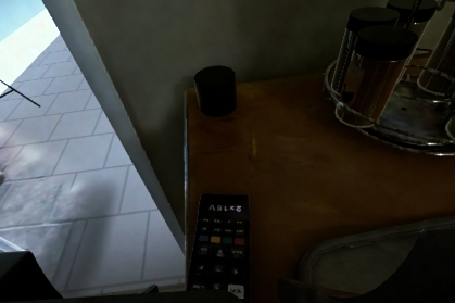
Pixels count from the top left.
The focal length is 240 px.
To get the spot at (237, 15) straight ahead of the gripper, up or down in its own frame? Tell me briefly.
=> The gripper should go up.
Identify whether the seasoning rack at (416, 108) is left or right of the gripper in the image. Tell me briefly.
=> I'd say right.
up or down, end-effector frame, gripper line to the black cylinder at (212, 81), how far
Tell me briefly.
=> Moving 103 millimeters up aligns it.
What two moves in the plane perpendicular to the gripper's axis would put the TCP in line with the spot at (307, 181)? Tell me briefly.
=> Shift it 95 millimeters to the right and 14 millimeters up.
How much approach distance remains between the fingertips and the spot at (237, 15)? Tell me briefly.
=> 260 millimeters or so.
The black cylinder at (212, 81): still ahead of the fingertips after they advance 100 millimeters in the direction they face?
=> Yes
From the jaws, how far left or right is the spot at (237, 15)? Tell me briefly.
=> Looks like 43 millimeters to the right.
